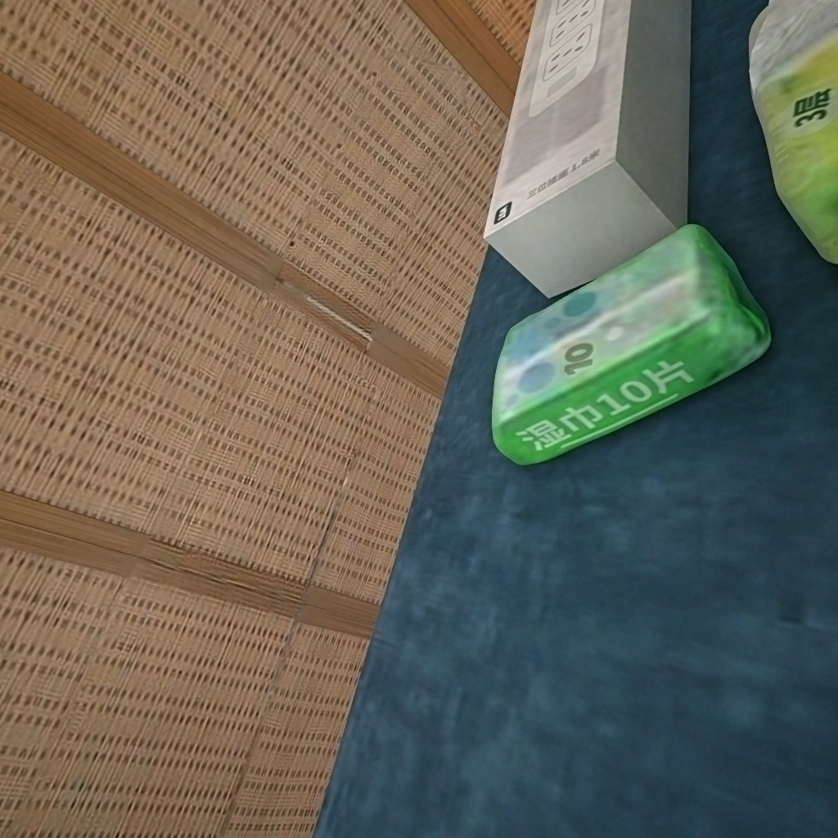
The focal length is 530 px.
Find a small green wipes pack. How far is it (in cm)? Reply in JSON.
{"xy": [597, 358], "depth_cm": 22.2}
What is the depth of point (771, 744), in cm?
15.3
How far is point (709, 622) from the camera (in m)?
0.178
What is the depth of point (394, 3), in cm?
80.9
